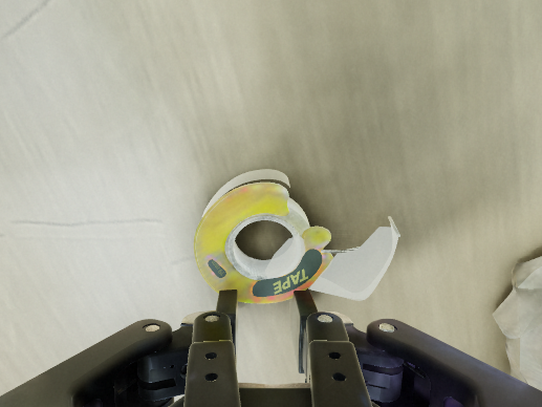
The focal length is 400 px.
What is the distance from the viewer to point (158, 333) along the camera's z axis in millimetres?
118

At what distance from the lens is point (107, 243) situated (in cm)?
16.9

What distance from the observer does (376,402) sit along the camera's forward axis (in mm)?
124

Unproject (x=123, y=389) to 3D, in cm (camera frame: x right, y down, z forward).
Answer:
(-4.4, 5.5, 11.6)

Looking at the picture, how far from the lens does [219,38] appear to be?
14.2 cm

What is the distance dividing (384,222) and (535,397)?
0.086m

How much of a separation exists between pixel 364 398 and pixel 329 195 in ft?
0.303

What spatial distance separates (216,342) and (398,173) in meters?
0.101

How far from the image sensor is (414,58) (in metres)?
0.147

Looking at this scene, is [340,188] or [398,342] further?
[340,188]

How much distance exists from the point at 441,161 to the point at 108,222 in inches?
5.51

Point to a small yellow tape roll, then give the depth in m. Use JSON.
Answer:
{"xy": [351, 268], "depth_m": 0.159}

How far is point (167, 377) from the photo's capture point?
121 mm

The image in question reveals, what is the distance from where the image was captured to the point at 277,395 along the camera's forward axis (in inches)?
3.71

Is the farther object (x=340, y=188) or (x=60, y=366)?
(x=340, y=188)

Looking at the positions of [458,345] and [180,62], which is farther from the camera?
[458,345]

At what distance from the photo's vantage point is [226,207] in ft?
0.486

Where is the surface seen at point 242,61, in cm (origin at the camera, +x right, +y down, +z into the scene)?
(-1.1, -5.2, 14.5)
